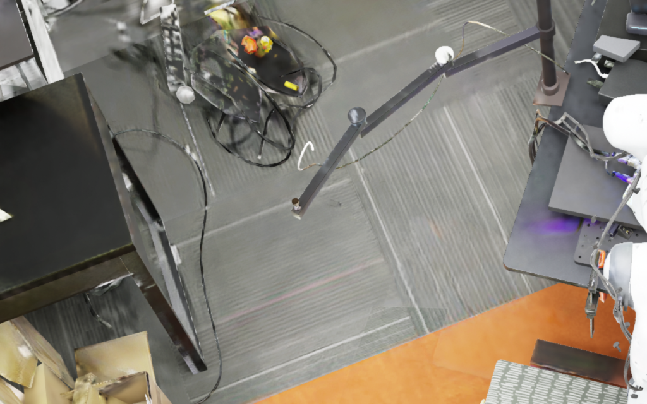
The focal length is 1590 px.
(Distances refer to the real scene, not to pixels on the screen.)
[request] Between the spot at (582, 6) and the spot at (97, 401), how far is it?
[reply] ~5.8 ft
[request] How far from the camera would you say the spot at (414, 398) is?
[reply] ~13.2 ft
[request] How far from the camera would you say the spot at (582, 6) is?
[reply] ~14.8 ft
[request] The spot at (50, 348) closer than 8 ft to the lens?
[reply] no
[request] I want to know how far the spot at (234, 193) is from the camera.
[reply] ~14.4 ft
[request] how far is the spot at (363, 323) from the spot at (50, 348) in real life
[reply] ~2.6 ft
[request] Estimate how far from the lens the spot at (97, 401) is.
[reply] ~12.5 ft
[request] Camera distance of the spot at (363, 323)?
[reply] ~13.6 ft
